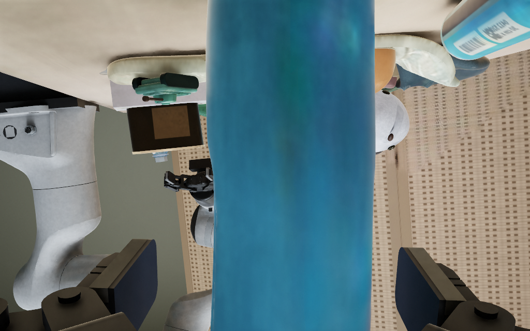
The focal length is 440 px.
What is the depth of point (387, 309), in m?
1.536
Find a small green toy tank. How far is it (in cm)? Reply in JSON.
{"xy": [163, 89], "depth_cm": 39.6}
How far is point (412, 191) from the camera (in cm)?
146.5
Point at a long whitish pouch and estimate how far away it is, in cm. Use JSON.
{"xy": [431, 59], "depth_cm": 44.1}
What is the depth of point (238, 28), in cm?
13.5
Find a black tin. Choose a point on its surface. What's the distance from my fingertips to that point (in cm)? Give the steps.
Where the fingertips would meet: at (275, 264), depth ≈ 15.2 cm
Black tin: at (148, 137), depth ≈ 58.2 cm
Forward = object depth - fingertip depth = 58.2 - 15.2 = 43.0 cm
Right of the fingertips ≈ -15.9 cm
Down from the fingertips ≈ -7.2 cm
Straight-line distance = sqrt(forward^2 + right^2 + down^2) = sqrt(43.0^2 + (-15.9)^2 + (-7.2)^2) = 46.4 cm
